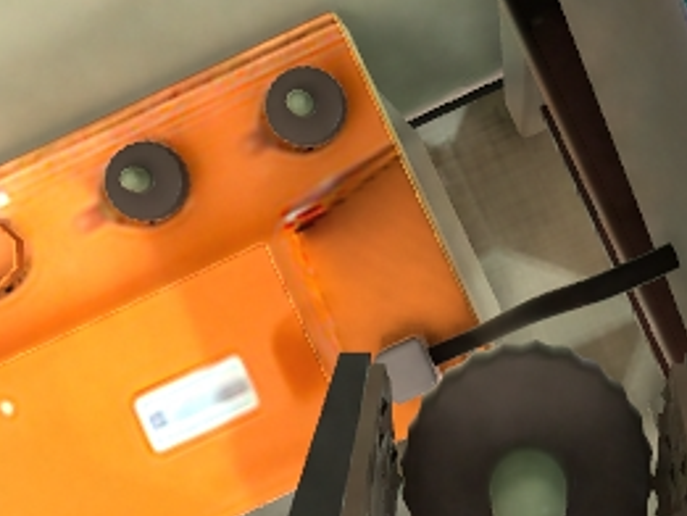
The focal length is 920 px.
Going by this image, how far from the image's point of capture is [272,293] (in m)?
0.418

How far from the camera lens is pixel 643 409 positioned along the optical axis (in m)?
0.765

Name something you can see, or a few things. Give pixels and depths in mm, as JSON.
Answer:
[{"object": "black cable", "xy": [648, 272], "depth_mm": 282}]

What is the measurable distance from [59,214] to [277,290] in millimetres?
104

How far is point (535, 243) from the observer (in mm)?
779

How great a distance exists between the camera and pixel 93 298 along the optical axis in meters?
0.438

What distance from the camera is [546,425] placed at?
12.2 centimetres

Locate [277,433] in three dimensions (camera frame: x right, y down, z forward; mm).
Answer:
(-27, 76, 419)

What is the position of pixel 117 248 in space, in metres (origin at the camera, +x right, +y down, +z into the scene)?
(-0.097, -0.005, 0.435)

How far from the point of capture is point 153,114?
16.97 inches

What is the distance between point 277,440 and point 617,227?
0.585ft

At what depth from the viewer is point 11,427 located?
0.440 metres

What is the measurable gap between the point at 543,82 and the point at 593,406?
247 mm

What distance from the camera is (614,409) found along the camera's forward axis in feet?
0.397
